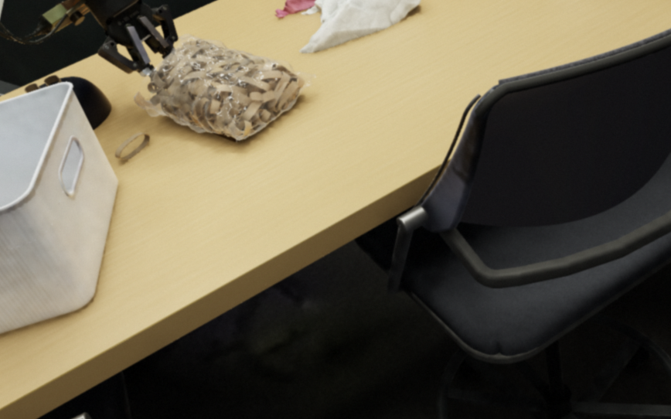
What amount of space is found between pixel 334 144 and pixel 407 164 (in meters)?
0.123

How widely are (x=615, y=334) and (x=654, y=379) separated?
0.516 feet

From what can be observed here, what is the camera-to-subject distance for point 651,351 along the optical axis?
1369 millimetres

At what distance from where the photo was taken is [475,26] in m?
1.056

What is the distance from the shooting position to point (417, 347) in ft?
6.093

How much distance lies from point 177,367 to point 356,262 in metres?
0.652

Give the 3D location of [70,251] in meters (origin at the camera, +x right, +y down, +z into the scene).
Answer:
(-0.295, 0.047, 0.741)

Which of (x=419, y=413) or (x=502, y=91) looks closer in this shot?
(x=502, y=91)

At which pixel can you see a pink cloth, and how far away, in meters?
(301, 1), 1.303 meters

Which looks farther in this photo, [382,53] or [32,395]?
[382,53]

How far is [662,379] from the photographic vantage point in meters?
1.595

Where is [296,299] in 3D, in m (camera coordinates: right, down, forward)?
(-0.125, 0.288, 2.128)

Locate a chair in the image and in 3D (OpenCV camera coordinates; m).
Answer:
(545, 259), at (0.298, 0.071, 0.941)

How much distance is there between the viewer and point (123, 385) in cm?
103.1

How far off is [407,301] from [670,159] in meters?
1.075

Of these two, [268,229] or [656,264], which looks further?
[656,264]

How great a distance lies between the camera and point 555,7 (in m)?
1.033

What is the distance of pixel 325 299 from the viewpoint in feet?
6.869

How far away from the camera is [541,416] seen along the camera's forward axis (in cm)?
146.1
